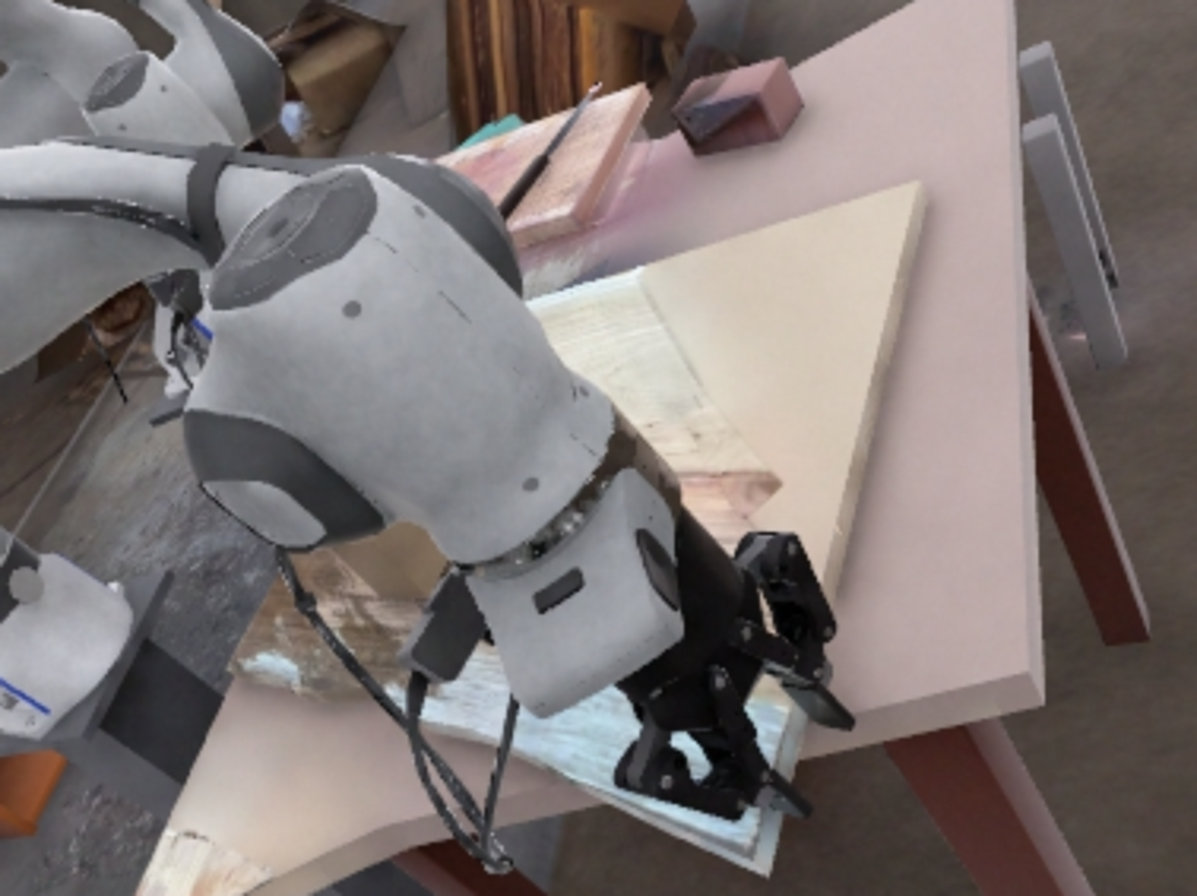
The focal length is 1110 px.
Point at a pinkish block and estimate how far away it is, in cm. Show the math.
Location: (745, 118)
Endpoints: (678, 126), (797, 94)
Span in pixels = sqrt((797 - 678)**2 + (126 - 94)**2) = 123 px
Physical span ~ 10.3 cm
Distance from the camera = focal length * physical span / span in pixels = 1110 * 10.3 / 123 = 93.0 cm
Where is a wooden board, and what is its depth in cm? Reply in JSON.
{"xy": [565, 207], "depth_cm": 106.9}
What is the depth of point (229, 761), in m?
0.863
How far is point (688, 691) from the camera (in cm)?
47.4
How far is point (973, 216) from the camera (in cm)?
74.3
